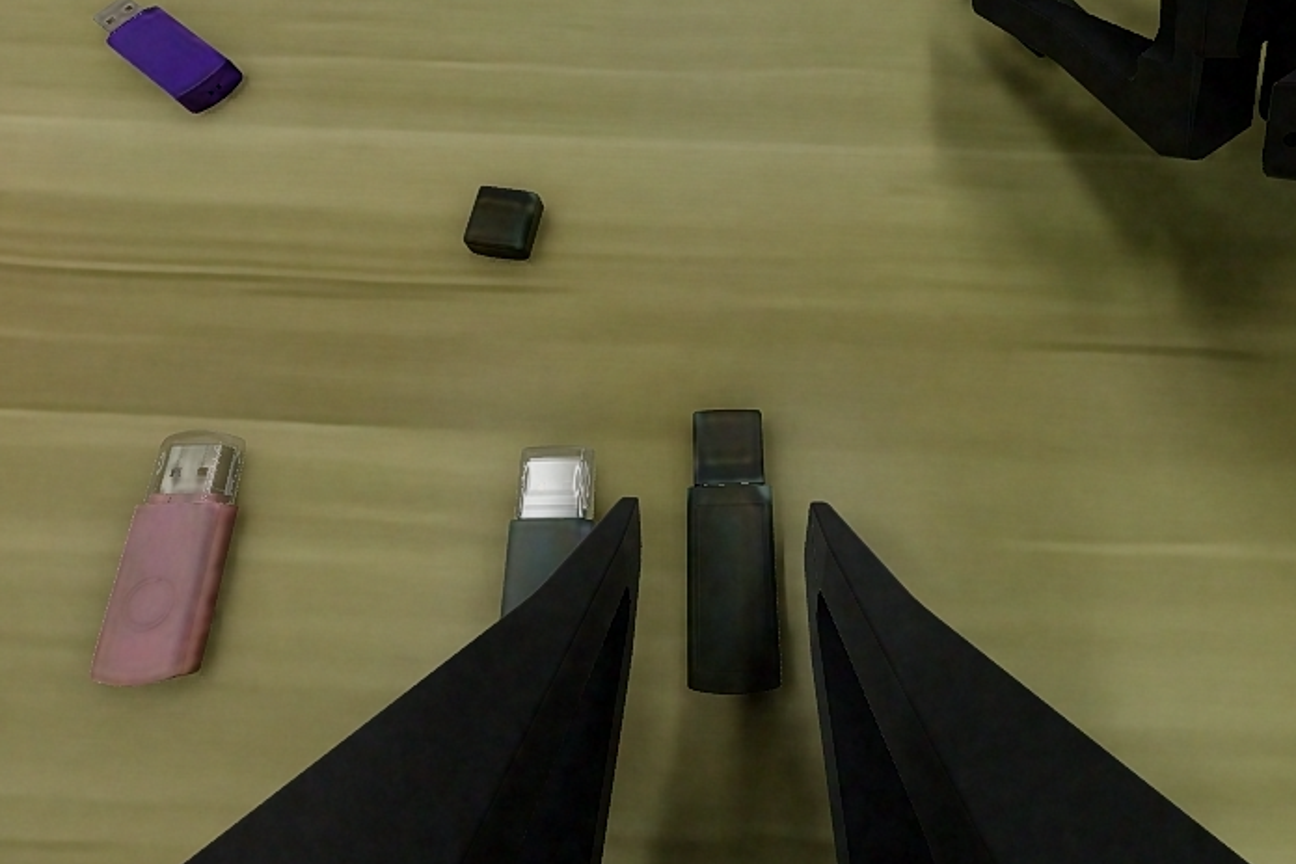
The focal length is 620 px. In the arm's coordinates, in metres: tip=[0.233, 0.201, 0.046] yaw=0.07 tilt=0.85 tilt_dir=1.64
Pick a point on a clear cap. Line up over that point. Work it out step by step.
Clear cap: pixel (192, 453)
Spot straight below the gripper: (722, 535)
Offset right in the picture ≈ -0.121 m
Offset up in the picture ≈ 0.017 m
Picture right, in the arm's axes = (cos(yaw), sin(yaw)) = (cos(0.07), sin(0.07)) = (0.998, 0.070)
Picture up, in the arm's axes = (-sin(yaw), cos(yaw)) = (-0.070, 0.998)
Move = offset right · picture right + offset up · picture up = -0.121 · (0.998, 0.070) + 0.017 · (-0.070, 0.998) = (-0.122, 0.008) m
Goal = tip + move = (0.233, 0.201) + (-0.122, 0.008) = (0.111, 0.209) m
Length of the move = √((-0.122)² + 0.008²) = 0.122 m
Lined up already (within 0.02 m)? 0.122 ≥ 0.02, so no
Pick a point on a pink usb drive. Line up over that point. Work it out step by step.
Pink usb drive: pixel (164, 572)
Spot straight below the gripper: (722, 535)
Offset right in the picture ≈ -0.120 m
Offset up in the picture ≈ -0.010 m
Picture right, in the arm's axes = (cos(yaw), sin(yaw)) = (cos(0.07), sin(0.07)) = (0.998, 0.070)
Picture up, in the arm's axes = (-sin(yaw), cos(yaw)) = (-0.070, 0.998)
Move = offset right · picture right + offset up · picture up = -0.120 · (0.998, 0.070) + (-0.010) · (-0.070, 0.998) = (-0.119, -0.018) m
Goal = tip + move = (0.233, 0.201) + (-0.119, -0.018) = (0.114, 0.183) m
Length of the move = √((-0.119)² + (-0.018)²) = 0.120 m
Lined up already (within 0.02 m)? 0.120 ≥ 0.02, so no
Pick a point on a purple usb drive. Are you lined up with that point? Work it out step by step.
Purple usb drive: pixel (215, 81)
Spot straight below the gripper: (722, 535)
Offset right in the picture ≈ -0.150 m
Offset up in the picture ≈ 0.126 m
Picture right, in the arm's axes = (cos(yaw), sin(yaw)) = (cos(0.07), sin(0.07)) = (0.998, 0.070)
Picture up, in the arm's axes = (-sin(yaw), cos(yaw)) = (-0.070, 0.998)
Move = offset right · picture right + offset up · picture up = -0.150 · (0.998, 0.070) + 0.126 · (-0.070, 0.998) = (-0.159, 0.115) m
Goal = tip + move = (0.233, 0.201) + (-0.159, 0.115) = (0.074, 0.316) m
Length of the move = √((-0.159)² + 0.115²) = 0.196 m
Lined up (within 0.02 m)? 0.196 ≥ 0.02, so no
